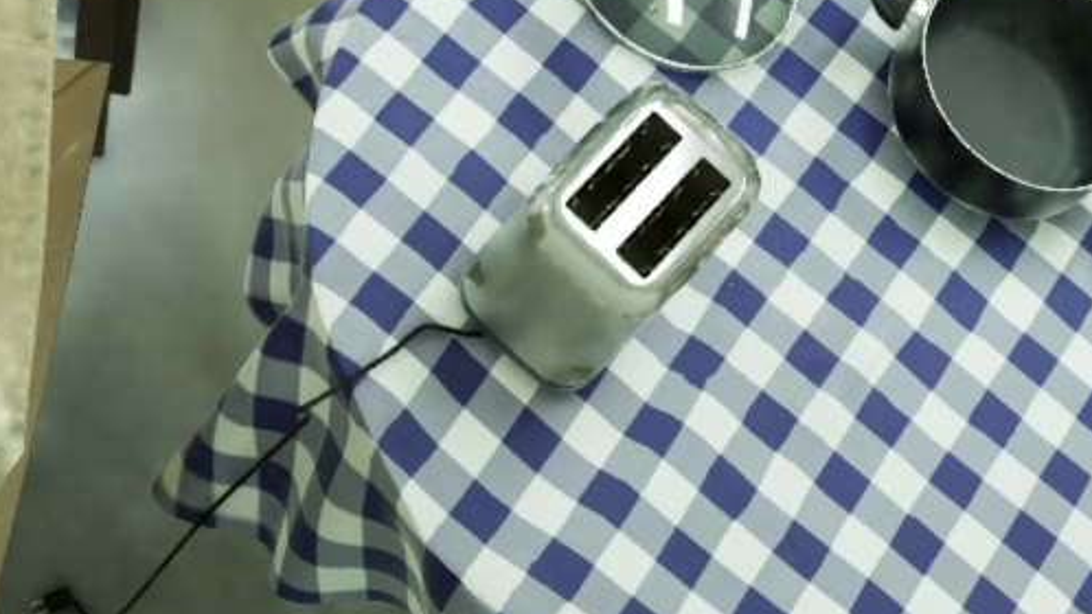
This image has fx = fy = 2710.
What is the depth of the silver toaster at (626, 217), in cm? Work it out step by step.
Real size ≈ 27.9 cm
Edge pixels: (500, 350), (720, 120)
Apparent size = √((720 − 500)² + (350 − 120)²) = 318 px
Depth = focal length × real size ÷ apparent size = 2710 × 27.9 ÷ 318 = 237.8 cm
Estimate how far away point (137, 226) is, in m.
3.149
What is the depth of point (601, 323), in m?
2.288
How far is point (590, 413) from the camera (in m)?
2.409
